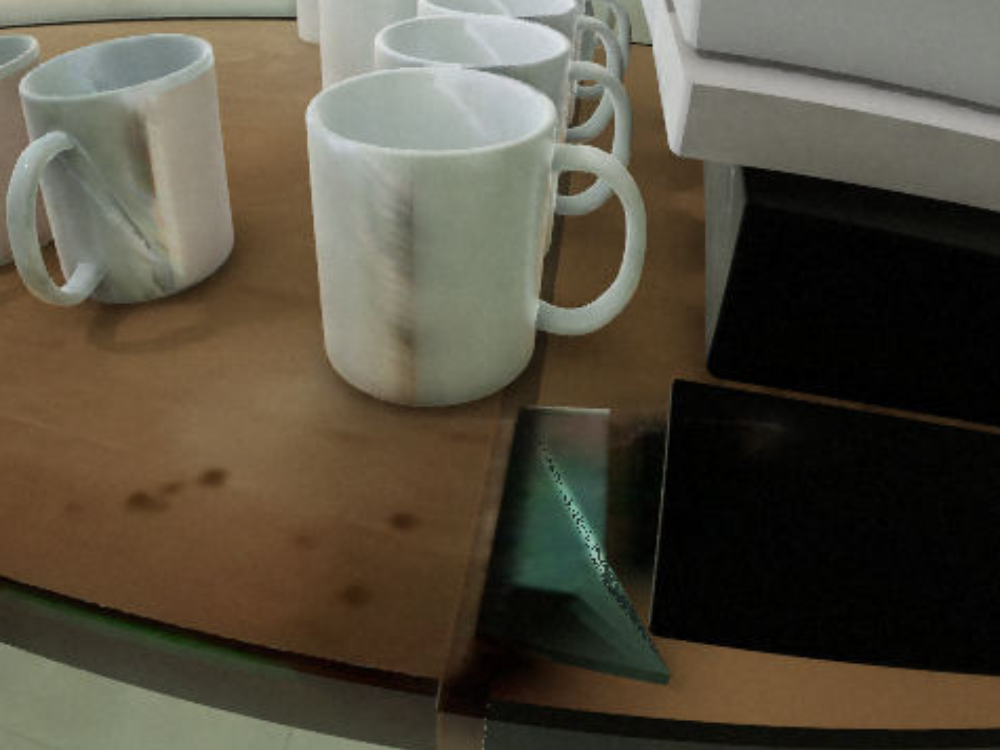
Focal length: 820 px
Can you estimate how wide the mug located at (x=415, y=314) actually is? 112 mm
